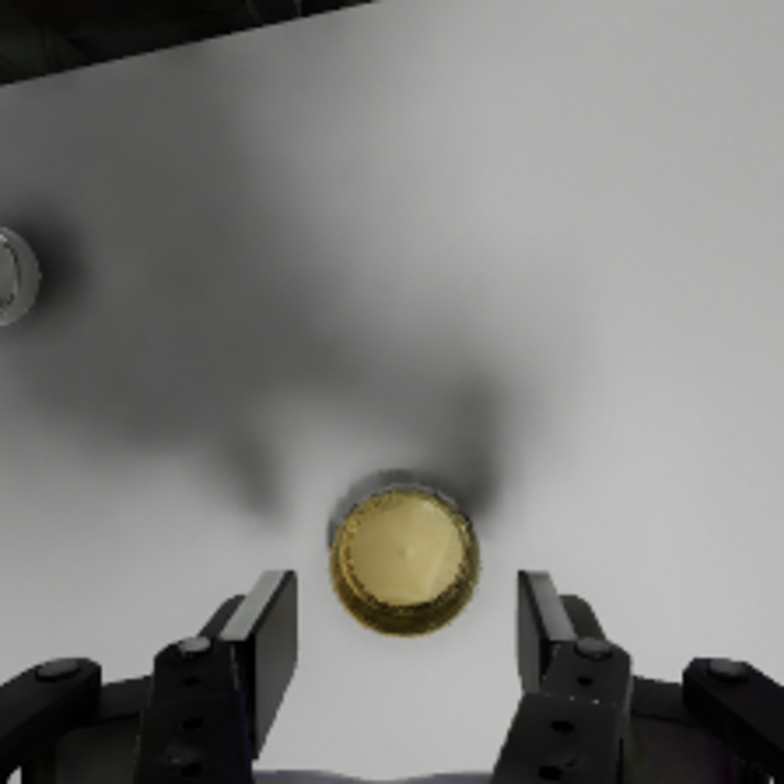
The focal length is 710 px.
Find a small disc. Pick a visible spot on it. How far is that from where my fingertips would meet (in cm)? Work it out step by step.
Where the fingertips would meet: at (404, 616), depth ~ 15.8 cm
Small disc: at (390, 551), depth ~ 19.9 cm
Ahead = object depth - fingertip depth = 19.9 - 15.8 = 4.1 cm
Right of the fingertips ~ -0.6 cm
Down from the fingertips ~ -0.3 cm
Total distance = sqrt(ahead**2 + right**2 + down**2) = sqrt(4.1**2 + (-0.6)**2 + (-0.3)**2) = 4.2 cm
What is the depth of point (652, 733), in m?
0.102
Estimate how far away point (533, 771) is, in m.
0.074
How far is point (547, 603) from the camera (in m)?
0.134
